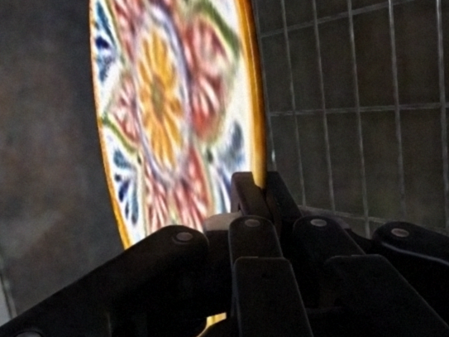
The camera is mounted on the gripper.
left shift needed to align gripper with the sink rack seen at (441,83)? (Y/N) -> N
As the gripper's camera sees it, which way, up or down, to aim at the sink rack seen at (441,83)? -> up
How deep is the sink rack seen at (441,83) relative to the fingertips, in the gripper's pointing direction? -> 11 centimetres
